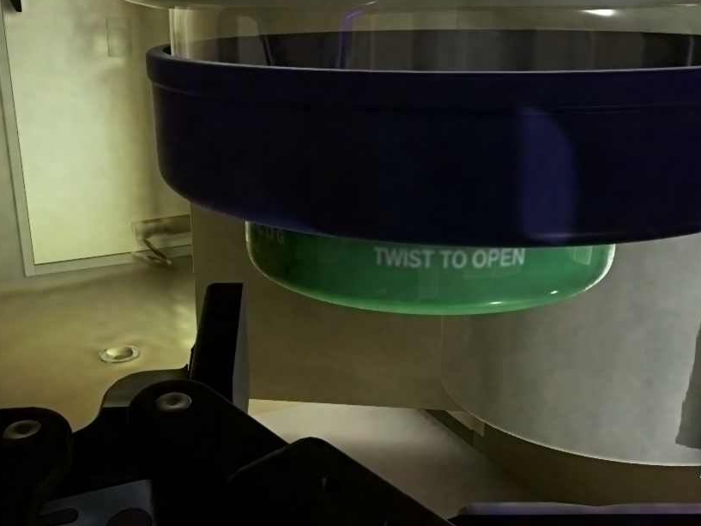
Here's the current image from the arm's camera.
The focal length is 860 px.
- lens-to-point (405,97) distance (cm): 11
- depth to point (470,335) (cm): 29
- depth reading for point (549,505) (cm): 10
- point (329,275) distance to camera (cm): 14
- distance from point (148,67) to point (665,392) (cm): 19
